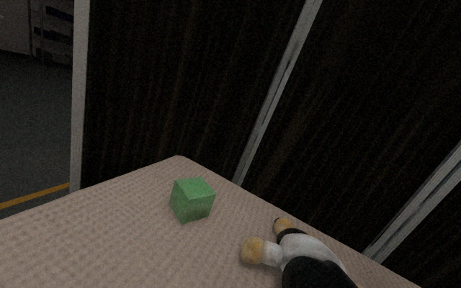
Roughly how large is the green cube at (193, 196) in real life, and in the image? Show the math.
Actual size ≈ 8.2 cm
Endpoints: (169, 204), (214, 191)
Size in pixels = √((214 - 169)² + (204 - 191)²) = 47 px
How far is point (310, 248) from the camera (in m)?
0.227
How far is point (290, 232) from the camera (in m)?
0.279
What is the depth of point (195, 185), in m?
0.296
